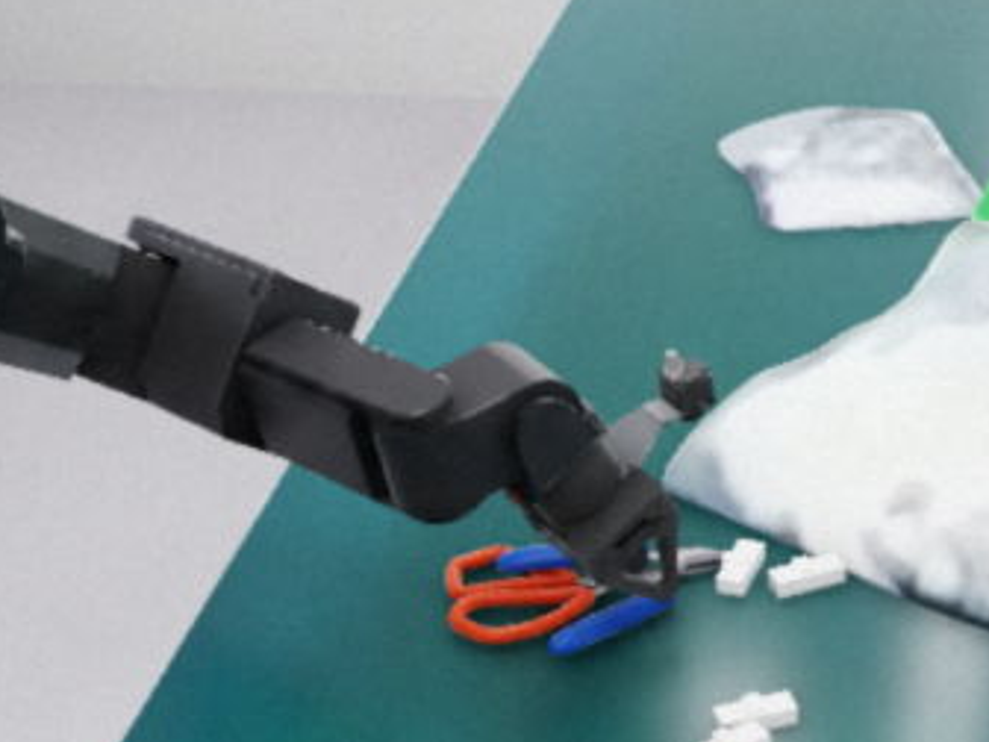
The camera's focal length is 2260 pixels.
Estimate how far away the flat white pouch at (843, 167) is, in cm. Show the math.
Actual size ≈ 18.8 cm
Endpoints: (742, 173), (956, 161)
Size in the image = √((956 − 742)² + (173 − 161)²) = 214 px
Depth = focal length × actual size ÷ size in the image = 2260 × 18.8 ÷ 214 = 198.5 cm
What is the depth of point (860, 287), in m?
1.812
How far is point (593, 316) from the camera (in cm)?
178.3
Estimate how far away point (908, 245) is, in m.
1.870
